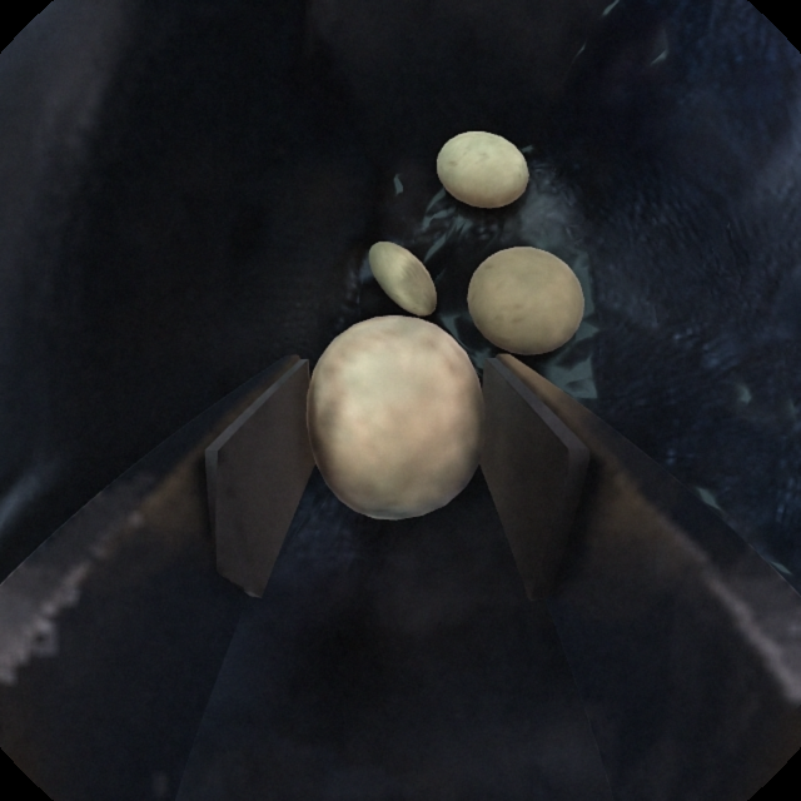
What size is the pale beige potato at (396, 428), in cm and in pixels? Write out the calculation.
True span ≈ 4.9 cm
Edges: (396, 315), (396, 519)
Span in pixels = 519 - 315 = 204 px
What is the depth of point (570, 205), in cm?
11.5
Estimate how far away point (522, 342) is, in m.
0.110
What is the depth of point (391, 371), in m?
0.077
